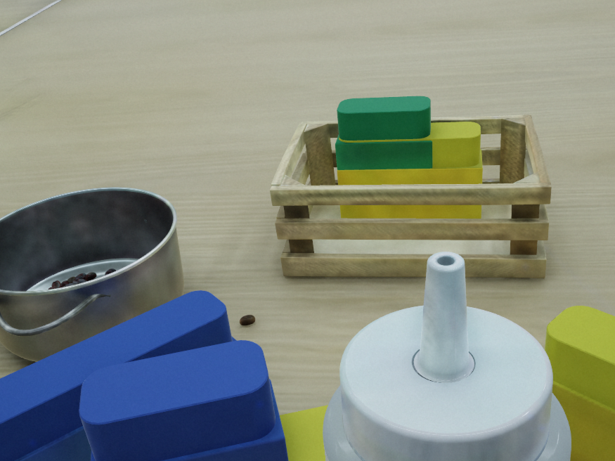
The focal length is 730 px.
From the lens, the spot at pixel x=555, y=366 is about 29 centimeters away.
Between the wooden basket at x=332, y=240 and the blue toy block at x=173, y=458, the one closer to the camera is the blue toy block.
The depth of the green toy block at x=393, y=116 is 46 centimeters.
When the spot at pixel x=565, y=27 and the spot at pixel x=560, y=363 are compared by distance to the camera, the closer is the spot at pixel x=560, y=363.
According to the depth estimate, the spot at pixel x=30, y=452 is 29 centimeters from the camera.
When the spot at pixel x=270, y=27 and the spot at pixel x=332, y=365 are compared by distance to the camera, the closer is the spot at pixel x=332, y=365.
